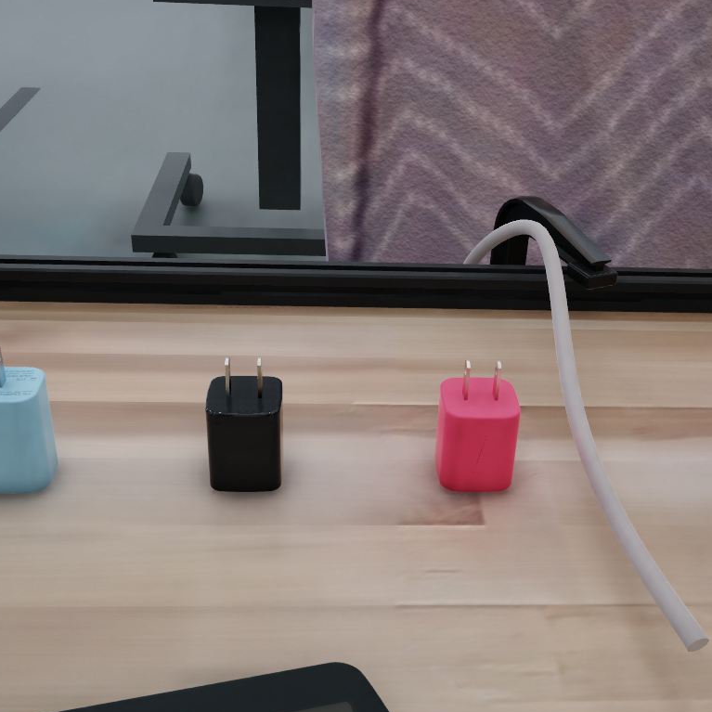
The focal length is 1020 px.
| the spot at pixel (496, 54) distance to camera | 103.8 centimetres |
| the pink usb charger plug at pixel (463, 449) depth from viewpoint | 41.4 centimetres |
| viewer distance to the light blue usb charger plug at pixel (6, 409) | 39.9 centimetres |
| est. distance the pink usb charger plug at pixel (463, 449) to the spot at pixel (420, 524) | 3.5 centimetres |
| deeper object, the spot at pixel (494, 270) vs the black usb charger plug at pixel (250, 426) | The spot at pixel (494, 270) |
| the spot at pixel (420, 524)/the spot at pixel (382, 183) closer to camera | The spot at pixel (420, 524) |
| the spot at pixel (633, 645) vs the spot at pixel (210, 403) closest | The spot at pixel (633, 645) |
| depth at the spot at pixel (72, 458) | 44.2 centimetres |
